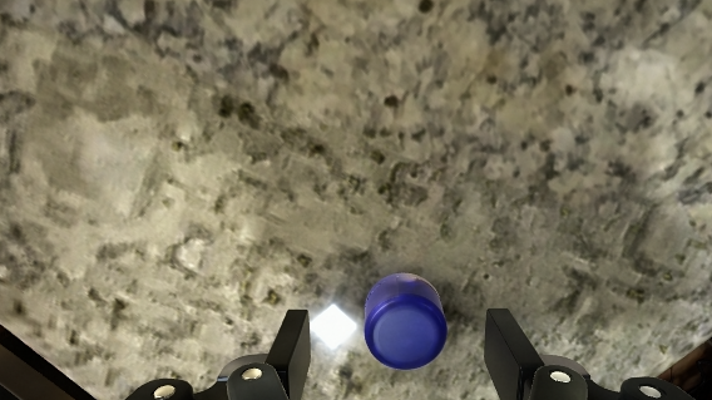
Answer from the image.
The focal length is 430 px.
How far must the jaws travel forward to reach the level of the spot at 686,128? (in centimeters) A rough figure will do. Spell it out.
Two centimetres.
How much more forward travel do the fingers need to be level with the spot at 392,223? (in centimeters) A rough figure will do. Spell it out.
Two centimetres.
L/R offset to the spot at 686,128 from the tips? (in centimeters) A rough figure will do. Spell it out.
Right ten centimetres.
pointing at the spot at 392,223: required horizontal and vertical move
(in centimeters) A rough figure will do. Spell it out.
Left zero centimetres, up three centimetres.
Do the fingers need to come up or go down in the wrist cam's view to aim at the spot at 686,128?
Up.
